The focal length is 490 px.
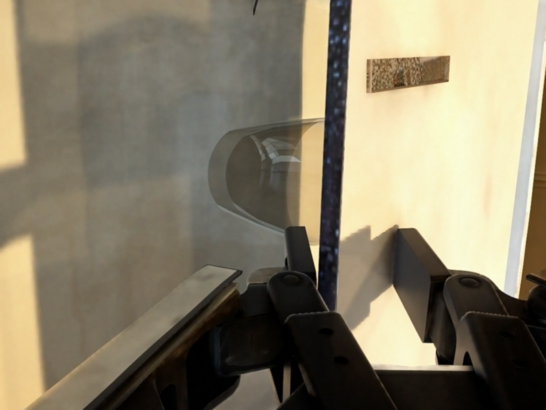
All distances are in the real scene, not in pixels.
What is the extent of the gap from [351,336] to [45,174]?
19.4 cm

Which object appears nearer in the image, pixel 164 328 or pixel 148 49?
pixel 164 328

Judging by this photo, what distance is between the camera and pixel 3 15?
212 millimetres

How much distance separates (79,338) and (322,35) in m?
0.29

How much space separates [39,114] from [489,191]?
22.6 centimetres

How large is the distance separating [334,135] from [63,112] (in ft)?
0.53

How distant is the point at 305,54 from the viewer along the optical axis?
386mm

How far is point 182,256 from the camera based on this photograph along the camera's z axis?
1.037ft

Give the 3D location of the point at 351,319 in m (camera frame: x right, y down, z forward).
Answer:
(0.024, 0.036, 0.155)

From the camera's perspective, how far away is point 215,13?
307 millimetres

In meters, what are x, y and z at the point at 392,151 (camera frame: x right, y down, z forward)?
(0.039, -0.018, 0.160)

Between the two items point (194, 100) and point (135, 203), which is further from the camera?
point (194, 100)

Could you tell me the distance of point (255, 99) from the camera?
0.35 m

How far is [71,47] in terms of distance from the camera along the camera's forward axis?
0.24 m

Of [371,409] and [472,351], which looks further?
[472,351]

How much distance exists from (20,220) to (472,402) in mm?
213

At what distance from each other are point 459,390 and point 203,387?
0.195 feet

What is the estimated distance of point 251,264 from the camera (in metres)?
0.37

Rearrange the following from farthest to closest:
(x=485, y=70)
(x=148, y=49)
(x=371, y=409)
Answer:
(x=148, y=49), (x=485, y=70), (x=371, y=409)

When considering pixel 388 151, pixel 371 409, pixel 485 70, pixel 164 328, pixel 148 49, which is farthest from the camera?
pixel 148 49

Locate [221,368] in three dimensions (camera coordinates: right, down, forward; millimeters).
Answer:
(-13, 40, 120)

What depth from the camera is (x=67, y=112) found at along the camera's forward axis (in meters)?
0.24

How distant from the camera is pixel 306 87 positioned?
0.39 metres
